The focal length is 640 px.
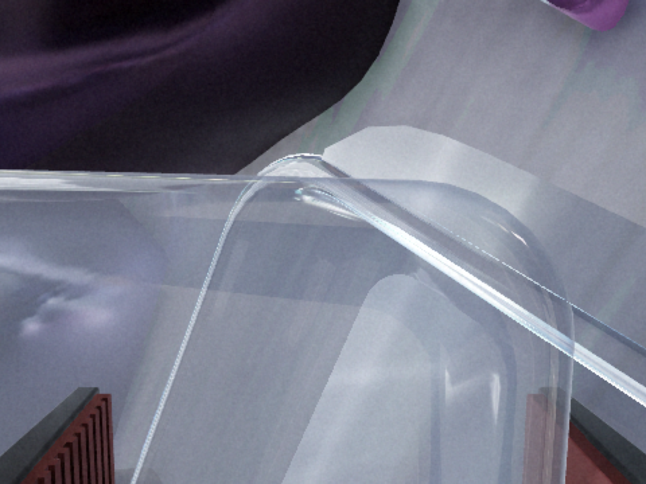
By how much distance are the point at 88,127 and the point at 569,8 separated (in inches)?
4.71

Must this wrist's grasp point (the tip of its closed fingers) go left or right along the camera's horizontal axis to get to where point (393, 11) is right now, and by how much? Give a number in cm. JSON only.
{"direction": "right", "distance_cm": 2.3}

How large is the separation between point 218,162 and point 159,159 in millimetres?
29

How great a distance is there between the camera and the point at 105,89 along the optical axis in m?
0.155

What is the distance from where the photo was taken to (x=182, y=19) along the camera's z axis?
0.470ft

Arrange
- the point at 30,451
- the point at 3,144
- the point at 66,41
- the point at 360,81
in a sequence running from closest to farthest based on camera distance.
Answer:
1. the point at 30,451
2. the point at 66,41
3. the point at 3,144
4. the point at 360,81

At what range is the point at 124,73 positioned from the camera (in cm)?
15.2

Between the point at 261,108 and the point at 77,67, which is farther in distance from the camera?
the point at 261,108

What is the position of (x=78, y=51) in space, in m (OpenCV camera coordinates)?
(-0.059, -0.046, 0.152)

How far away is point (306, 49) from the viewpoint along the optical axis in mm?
169

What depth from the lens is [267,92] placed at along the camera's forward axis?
0.175m

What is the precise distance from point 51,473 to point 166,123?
0.099 metres

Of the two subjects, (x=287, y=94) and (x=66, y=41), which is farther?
(x=287, y=94)

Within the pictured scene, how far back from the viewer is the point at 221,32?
14.9 cm

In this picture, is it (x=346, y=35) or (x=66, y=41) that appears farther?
(x=346, y=35)

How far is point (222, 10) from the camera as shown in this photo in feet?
0.475

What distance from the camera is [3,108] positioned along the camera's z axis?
0.553 ft

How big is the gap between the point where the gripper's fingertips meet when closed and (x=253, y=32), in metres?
0.091

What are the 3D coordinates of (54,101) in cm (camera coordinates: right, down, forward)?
(-6.9, -3.6, 16.3)

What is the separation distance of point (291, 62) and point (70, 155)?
67 millimetres

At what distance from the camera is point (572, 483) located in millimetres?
114

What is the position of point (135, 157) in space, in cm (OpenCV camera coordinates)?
(-5.6, -2.5, 19.0)

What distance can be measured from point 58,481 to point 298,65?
116mm

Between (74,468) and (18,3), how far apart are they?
0.111 m

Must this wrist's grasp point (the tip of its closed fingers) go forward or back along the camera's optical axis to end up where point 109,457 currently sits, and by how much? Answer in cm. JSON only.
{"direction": "back", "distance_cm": 1.8}

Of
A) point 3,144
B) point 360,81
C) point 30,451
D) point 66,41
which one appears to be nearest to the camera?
point 30,451

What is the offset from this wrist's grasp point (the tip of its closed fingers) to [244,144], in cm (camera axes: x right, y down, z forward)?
(-2.5, -7.3, 6.3)
